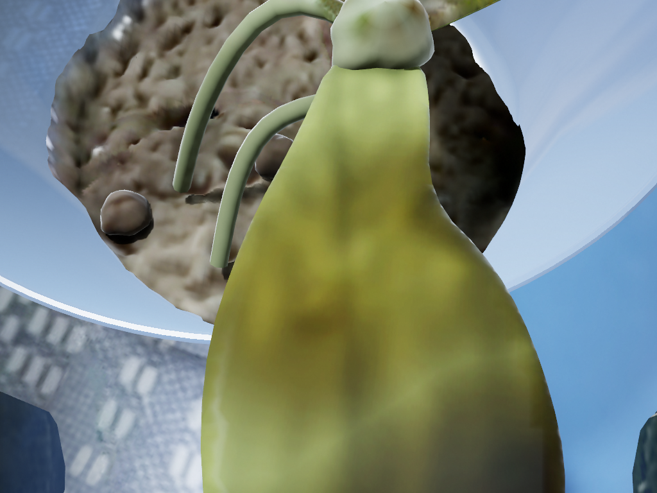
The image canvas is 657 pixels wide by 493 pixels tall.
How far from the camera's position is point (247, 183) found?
0.687ft

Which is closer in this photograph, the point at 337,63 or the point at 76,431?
the point at 337,63

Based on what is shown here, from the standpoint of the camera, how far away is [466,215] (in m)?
0.203

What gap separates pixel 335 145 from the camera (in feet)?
0.421

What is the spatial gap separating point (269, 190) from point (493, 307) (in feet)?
0.128

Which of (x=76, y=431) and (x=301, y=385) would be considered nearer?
(x=301, y=385)

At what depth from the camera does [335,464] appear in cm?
9.2

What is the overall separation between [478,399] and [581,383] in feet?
0.367

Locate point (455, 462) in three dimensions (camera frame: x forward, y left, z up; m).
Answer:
(0.092, -0.016, -0.027)

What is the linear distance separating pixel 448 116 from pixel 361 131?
88 mm

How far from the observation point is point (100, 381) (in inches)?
7.76

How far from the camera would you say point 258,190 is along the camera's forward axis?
0.204m

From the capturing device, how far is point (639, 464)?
85 mm

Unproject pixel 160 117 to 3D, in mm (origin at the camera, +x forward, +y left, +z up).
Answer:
(217, 49, 37)

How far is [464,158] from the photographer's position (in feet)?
0.686

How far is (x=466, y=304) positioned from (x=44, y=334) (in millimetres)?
137

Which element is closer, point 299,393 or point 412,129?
point 299,393
